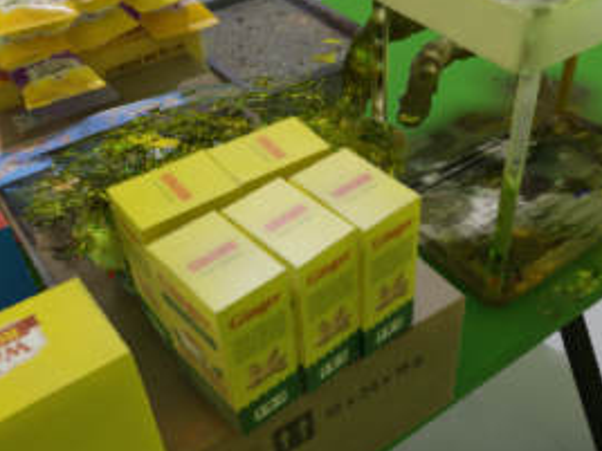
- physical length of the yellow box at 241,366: 13.1 cm
